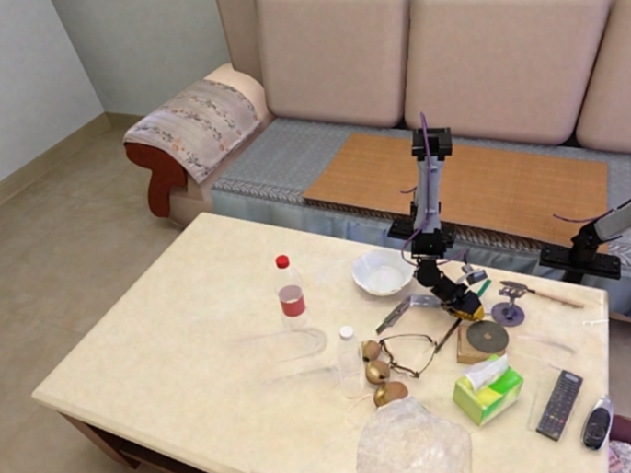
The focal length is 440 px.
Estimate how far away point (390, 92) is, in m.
1.911
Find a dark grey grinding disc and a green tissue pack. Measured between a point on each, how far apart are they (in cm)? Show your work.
Dark grey grinding disc: at (490, 343), depth ≈ 106.6 cm
Green tissue pack: at (477, 394), depth ≈ 93.1 cm
Difference across the image ≈ 11.7 cm
Depth difference = 106.6 − 93.1 = 13.5 cm
Distance = √(difference across the image² + depth difference²) = √(11.7² + 13.5²) = 17.9 cm
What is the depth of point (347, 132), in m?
2.046
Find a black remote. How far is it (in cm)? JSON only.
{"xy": [562, 409], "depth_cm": 95.8}
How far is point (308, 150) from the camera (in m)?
1.970
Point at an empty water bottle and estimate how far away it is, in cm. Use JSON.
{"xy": [353, 384], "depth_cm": 101.3}
